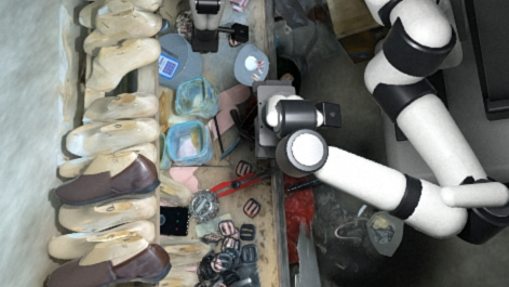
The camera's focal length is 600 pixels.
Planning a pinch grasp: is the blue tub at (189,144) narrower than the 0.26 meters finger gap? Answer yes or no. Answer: yes
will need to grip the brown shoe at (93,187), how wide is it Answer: 0.10 meters wide.
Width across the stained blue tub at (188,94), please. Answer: 0.12 meters or so.
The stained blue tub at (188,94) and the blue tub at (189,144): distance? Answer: Best guess: 0.14 meters.
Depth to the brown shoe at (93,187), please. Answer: About 1.31 meters from the camera.
